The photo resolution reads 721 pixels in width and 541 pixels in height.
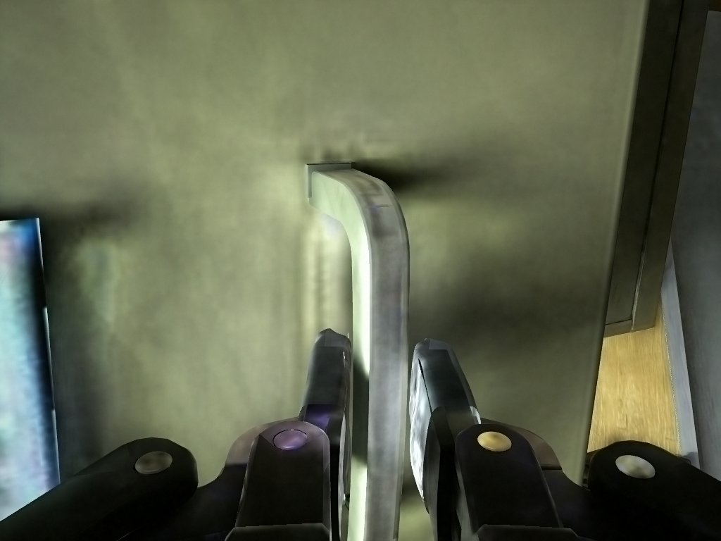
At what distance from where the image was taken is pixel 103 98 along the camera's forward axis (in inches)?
4.27

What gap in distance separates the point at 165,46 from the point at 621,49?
4.64 inches

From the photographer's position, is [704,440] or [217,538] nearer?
[217,538]

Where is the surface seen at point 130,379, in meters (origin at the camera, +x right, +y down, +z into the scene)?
(-0.048, 0.023, 0.124)

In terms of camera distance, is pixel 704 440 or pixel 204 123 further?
pixel 704 440

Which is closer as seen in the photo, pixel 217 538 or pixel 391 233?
pixel 217 538

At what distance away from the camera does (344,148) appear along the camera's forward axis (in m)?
0.13

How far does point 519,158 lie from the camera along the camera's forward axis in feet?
0.50

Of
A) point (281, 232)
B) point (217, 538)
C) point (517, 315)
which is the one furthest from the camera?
point (517, 315)

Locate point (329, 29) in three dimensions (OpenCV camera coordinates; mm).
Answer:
(-7, -50, 123)

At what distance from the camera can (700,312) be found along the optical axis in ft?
2.41

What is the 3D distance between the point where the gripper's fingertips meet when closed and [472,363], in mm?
39

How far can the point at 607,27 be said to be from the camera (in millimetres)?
155

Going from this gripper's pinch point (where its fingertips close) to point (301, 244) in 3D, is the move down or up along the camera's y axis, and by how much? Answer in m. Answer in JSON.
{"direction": "up", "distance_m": 0.030}

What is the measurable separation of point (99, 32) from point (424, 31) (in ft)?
0.22

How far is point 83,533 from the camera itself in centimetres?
7.2

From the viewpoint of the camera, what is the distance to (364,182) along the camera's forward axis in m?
0.12

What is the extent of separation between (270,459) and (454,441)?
3.0 centimetres

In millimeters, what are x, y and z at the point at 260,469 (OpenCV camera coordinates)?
(-14, 28, 83)

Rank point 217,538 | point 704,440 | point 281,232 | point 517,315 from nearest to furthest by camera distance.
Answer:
point 217,538
point 281,232
point 517,315
point 704,440

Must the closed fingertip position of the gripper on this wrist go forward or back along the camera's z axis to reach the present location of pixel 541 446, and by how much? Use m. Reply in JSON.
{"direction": "back", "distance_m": 0.037}

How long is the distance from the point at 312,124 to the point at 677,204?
724 mm

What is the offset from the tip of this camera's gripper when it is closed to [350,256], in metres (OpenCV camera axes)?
(-0.007, -0.028, 0.004)

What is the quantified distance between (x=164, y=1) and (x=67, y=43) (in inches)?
0.74

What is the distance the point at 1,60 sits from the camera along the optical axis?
0.330 feet

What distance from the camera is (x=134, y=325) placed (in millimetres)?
122
